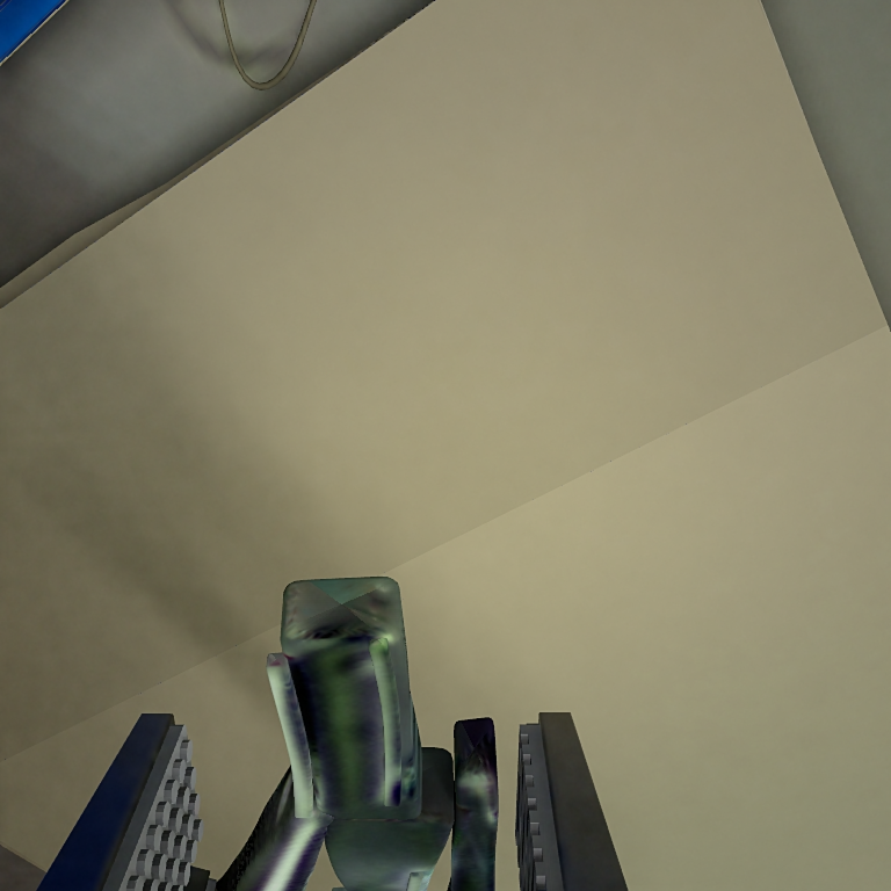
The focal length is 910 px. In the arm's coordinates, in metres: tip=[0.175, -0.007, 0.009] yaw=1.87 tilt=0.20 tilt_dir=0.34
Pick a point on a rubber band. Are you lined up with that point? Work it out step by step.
Rubber band: at (295, 56)
Spot straight below the gripper: (364, 703)
Offset right in the image ≈ -0.022 m
Offset up in the image ≈ 0.075 m
Image right, in the arm's axes = (cos(yaw), sin(yaw)) = (cos(1.87), sin(1.87)) = (-0.295, 0.956)
Image up, in the arm's axes = (-sin(yaw), cos(yaw)) = (-0.956, -0.295)
Move = offset right * image right + offset up * image up = -0.022 * (-0.295, 0.956) + 0.075 * (-0.956, -0.295) = (-0.065, -0.043) m
Target = tip + move = (0.175, -0.007) + (-0.065, -0.043) = (0.110, -0.050) m
Distance to move = sqrt((-0.065)^2 + (-0.043)^2) = 0.078 m
Lined up (within 0.02 m)? 0.078 >= 0.02, so no
